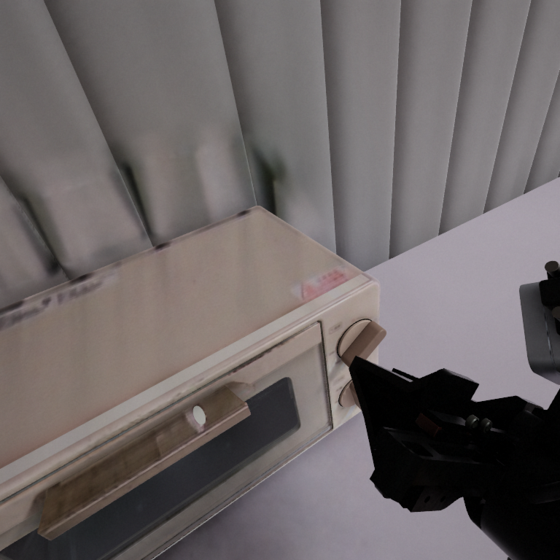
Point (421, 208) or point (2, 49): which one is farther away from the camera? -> Point (421, 208).
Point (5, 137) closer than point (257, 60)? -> Yes.
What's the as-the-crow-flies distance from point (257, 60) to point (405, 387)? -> 36.8 cm.
